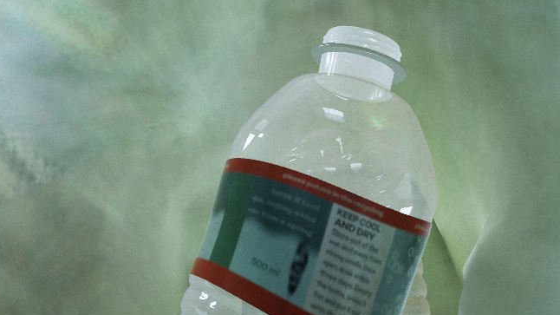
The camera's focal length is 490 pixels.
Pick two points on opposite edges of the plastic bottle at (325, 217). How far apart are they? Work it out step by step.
Physical size: about 6.5 cm
Opposite edges: (219, 183), (423, 249)
Size in pixels = sqrt((423 - 219)^2 + (249 - 183)^2) = 214 px
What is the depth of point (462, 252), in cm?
22.8
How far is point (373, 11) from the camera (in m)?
0.177
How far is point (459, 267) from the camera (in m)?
0.237
